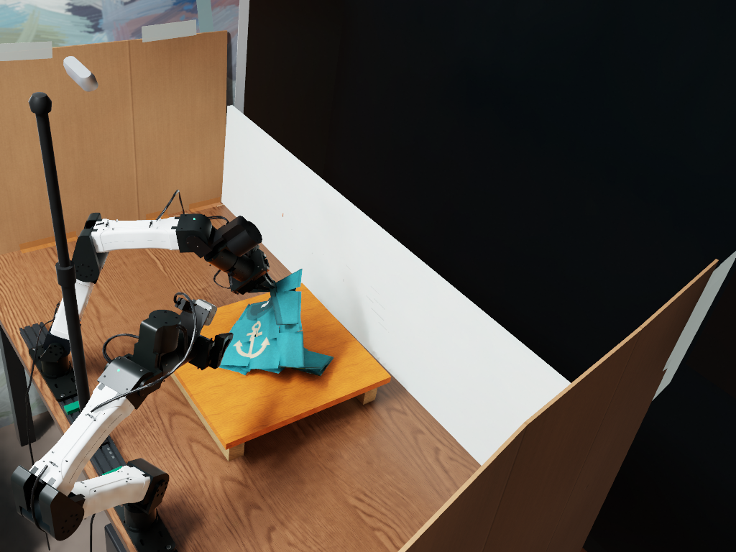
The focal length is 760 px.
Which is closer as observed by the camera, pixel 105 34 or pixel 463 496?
pixel 463 496

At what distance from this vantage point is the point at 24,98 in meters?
2.07

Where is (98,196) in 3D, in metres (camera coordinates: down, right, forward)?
(-0.246, -0.835, 2.366)

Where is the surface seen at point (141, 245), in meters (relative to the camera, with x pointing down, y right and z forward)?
(-0.066, -0.488, 1.642)

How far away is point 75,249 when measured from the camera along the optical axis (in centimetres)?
162.0

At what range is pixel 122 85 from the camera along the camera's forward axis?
2.23 metres

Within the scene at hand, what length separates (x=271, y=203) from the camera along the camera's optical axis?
94.28 inches

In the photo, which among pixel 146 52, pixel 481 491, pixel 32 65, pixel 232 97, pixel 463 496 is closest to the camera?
pixel 463 496

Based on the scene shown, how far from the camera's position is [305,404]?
183.1 centimetres

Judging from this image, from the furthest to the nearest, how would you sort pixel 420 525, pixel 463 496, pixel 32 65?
pixel 32 65, pixel 420 525, pixel 463 496

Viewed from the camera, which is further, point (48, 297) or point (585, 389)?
point (48, 297)

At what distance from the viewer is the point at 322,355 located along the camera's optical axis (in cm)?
195.2

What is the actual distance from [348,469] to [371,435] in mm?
127

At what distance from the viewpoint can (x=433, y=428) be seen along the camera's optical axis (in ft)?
6.42

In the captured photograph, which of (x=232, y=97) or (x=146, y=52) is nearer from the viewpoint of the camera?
(x=146, y=52)

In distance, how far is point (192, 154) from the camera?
250.0 cm

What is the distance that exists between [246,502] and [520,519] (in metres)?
0.78

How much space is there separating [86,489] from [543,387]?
0.94 meters

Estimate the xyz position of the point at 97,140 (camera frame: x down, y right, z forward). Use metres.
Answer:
(-0.403, -0.804, 2.267)

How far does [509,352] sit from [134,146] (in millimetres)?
1351

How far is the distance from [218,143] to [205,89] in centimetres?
20.0

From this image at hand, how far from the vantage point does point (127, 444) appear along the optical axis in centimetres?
177.5

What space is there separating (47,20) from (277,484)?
1343 millimetres
